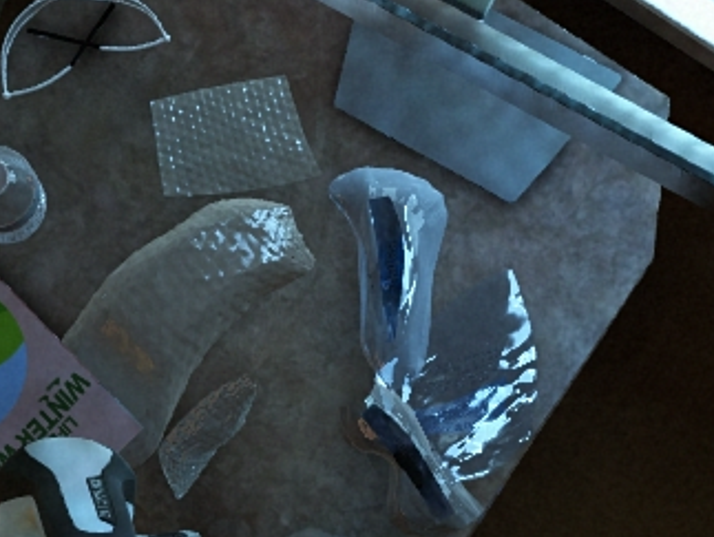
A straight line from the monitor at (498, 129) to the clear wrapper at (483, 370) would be 20 cm long.
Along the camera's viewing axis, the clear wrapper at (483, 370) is 383 cm out.
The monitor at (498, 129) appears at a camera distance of 385 cm.
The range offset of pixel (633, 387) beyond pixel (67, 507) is 112 cm.
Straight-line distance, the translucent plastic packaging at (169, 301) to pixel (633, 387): 73 cm.
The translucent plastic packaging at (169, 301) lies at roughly 379 cm from the camera.
